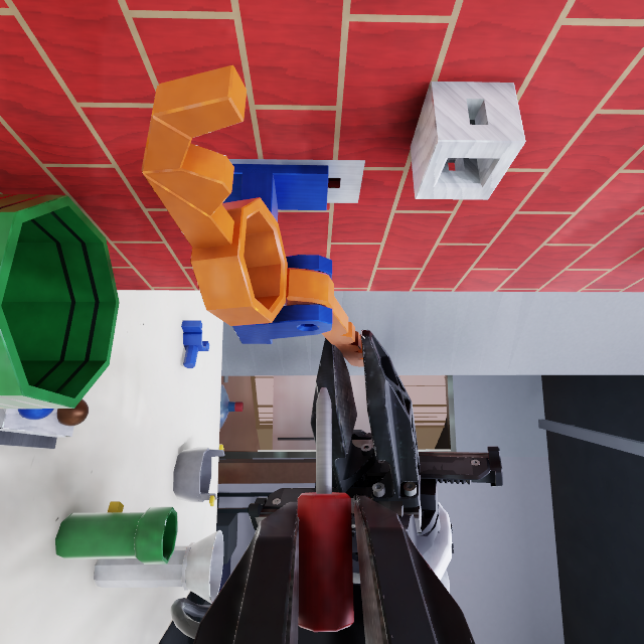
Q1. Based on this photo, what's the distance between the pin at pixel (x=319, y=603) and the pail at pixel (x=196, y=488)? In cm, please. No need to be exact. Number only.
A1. 38

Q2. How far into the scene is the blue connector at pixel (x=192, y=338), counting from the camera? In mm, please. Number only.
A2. 468

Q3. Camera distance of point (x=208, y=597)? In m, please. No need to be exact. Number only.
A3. 0.27

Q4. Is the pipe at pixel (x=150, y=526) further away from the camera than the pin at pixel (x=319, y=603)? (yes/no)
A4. yes

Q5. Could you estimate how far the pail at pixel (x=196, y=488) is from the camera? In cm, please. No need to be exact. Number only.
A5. 43

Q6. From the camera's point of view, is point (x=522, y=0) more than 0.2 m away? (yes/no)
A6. no

